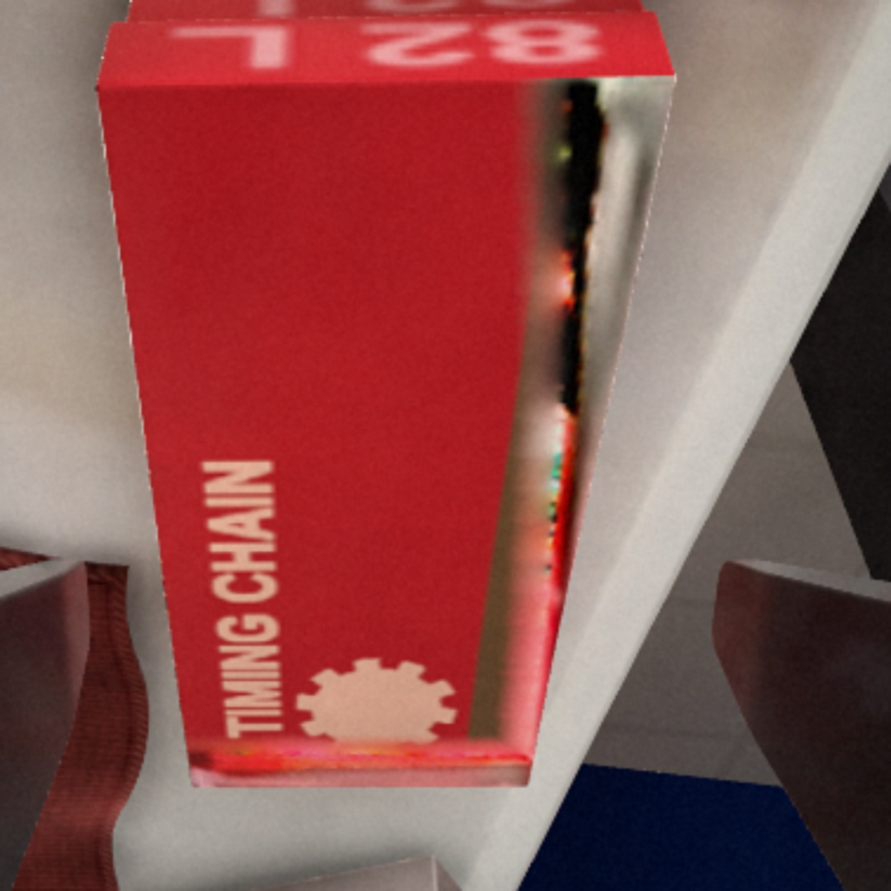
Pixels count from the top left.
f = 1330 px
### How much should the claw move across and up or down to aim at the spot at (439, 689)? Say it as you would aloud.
right eleven millimetres, down thirty-nine millimetres

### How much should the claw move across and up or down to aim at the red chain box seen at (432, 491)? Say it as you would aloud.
right six millimetres, up two millimetres

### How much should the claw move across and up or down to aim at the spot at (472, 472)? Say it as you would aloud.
right eleven millimetres, up five millimetres

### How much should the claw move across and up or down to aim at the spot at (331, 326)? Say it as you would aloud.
left eight millimetres, up twenty-seven millimetres

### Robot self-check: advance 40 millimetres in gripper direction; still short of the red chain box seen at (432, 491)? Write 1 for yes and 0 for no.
0

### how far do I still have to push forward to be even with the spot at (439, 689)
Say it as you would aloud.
forty-three millimetres

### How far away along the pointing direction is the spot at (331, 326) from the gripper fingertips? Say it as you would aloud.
fourteen millimetres

